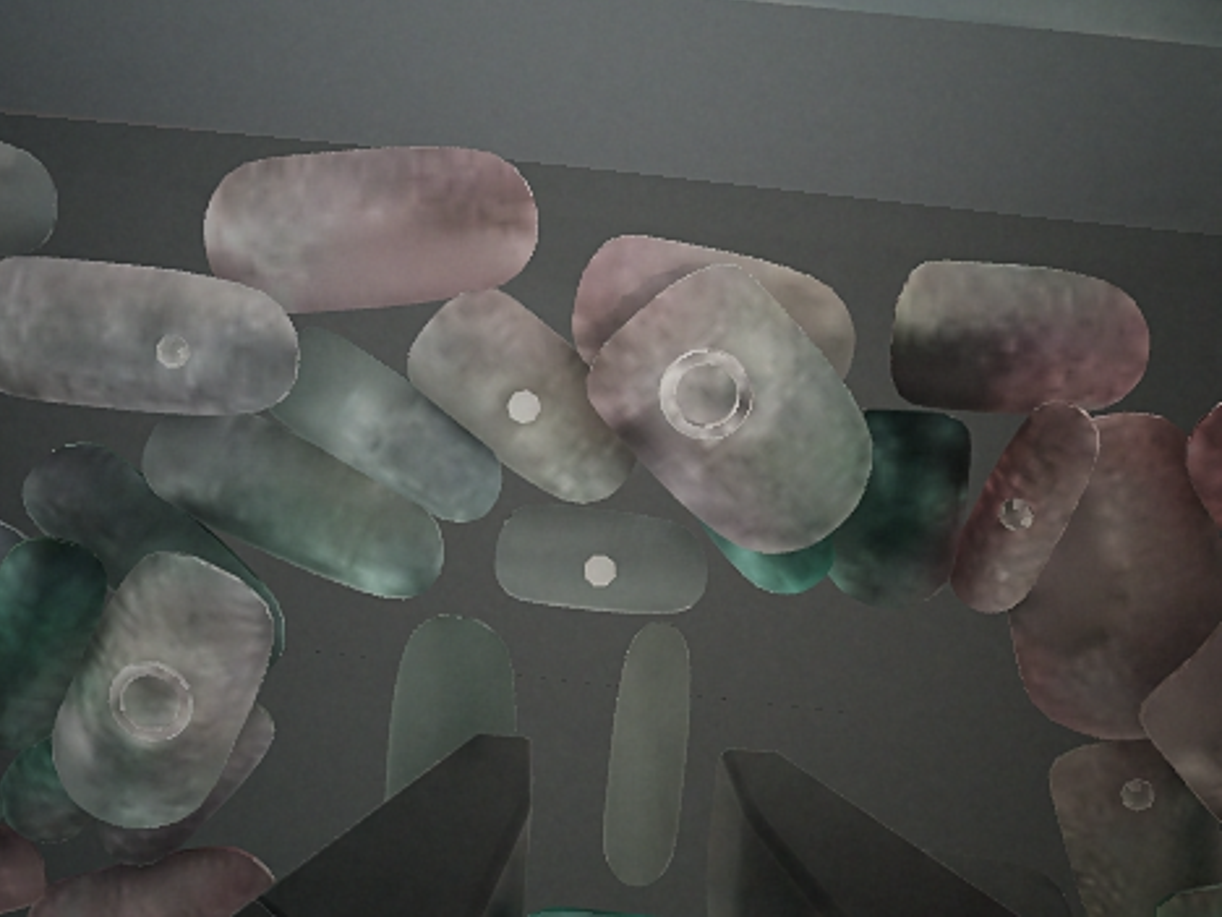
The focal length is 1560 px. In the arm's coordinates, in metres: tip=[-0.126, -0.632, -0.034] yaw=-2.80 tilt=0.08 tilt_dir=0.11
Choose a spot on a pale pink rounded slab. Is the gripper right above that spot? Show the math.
Pale pink rounded slab: at (434, 244)
Spot straight below the gripper: (625, 744)
Error right in the image ≈ -0.017 m
Error up in the image ≈ 0.038 m
Image right, in the arm's axes = (cos(yaw), sin(yaw)) = (cos(-2.80), sin(-2.80)) = (-0.942, -0.335)
Image up, in the arm's axes = (-sin(yaw), cos(yaw)) = (0.335, -0.942)
Move = error right · image right + error up · image up = -0.017 · (-0.942, -0.335) + 0.038 · (0.335, -0.942) = (0.029, -0.030) m
New position = tip + move = (-0.126, -0.632) + (0.029, -0.030) = (-0.097, -0.662) m
Length of the move = √(0.029² + (-0.030)²) = 0.042 m
Lined up (within 0.02 m)? 0.042 ≥ 0.02, so no
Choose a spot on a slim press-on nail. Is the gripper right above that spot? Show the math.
Slim press-on nail: at (651, 803)
Spot straight below the gripper: (625, 744)
Error right in the image ≈ 0.002 m
Error up in the image ≈ -0.004 m
Image right, in the arm's axes = (cos(yaw), sin(yaw)) = (cos(-2.80), sin(-2.80)) = (-0.942, -0.335)
Image up, in the arm's axes = (-sin(yaw), cos(yaw)) = (0.335, -0.942)
Move = error right · image right + error up · image up = 0.002 · (-0.942, -0.335) + (-0.004) · (0.335, -0.942) = (-0.003, 0.003) m
New position = tip + move = (-0.126, -0.632) + (-0.003, 0.003) = (-0.129, -0.629) m
Length of the move = √((-0.003)² + 0.003²) = 0.004 m
Lined up (within 0.02 m)? 0.004 < 0.02, so yes
